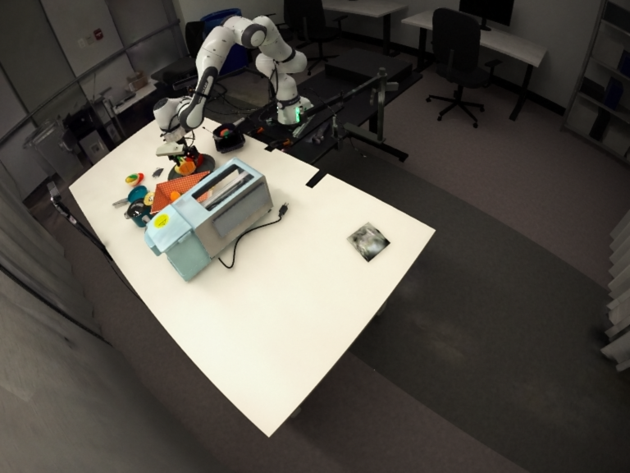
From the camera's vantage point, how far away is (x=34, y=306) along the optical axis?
1.021 m

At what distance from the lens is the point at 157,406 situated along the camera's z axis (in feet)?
4.670

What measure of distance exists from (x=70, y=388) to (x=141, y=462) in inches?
13.79

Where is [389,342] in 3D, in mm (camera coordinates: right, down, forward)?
(411, 583, 1696)

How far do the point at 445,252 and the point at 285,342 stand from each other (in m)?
1.411

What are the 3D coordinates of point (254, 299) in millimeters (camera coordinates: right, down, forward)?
(-204, 212, 1067)

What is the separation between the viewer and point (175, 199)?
1.328 metres

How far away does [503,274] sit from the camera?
1.850 m

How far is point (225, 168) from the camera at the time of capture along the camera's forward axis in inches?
45.97

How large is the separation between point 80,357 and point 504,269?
243.9cm

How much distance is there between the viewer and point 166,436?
114.5 cm

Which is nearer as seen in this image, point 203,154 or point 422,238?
point 422,238

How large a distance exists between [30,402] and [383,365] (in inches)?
62.12

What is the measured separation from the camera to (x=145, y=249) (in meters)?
1.240

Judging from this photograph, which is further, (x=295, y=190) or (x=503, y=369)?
(x=503, y=369)

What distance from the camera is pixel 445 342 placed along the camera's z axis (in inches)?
65.09

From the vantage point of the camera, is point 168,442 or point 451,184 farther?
point 451,184
